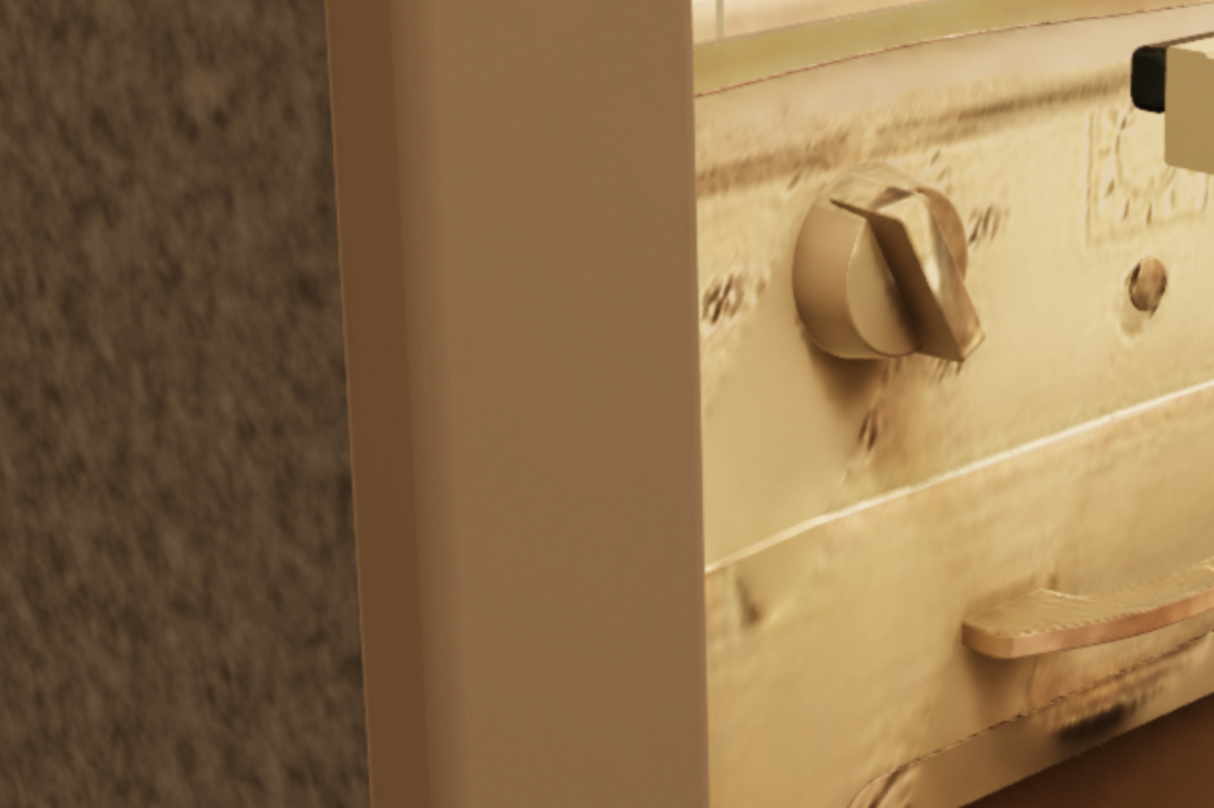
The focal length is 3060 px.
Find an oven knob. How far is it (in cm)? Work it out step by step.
Location: (858, 256)
Opposite edges: (886, 357), (895, 164)
Apparent span = √((895 − 886)² + (357 − 164)²) = 193 px
Physical span ≈ 3.9 cm
Distance = focal length × physical span ÷ apparent span = 3060 × 3.9 ÷ 193 = 61.8 cm
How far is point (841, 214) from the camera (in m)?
0.60
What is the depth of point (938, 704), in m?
0.67
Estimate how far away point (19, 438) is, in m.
0.42
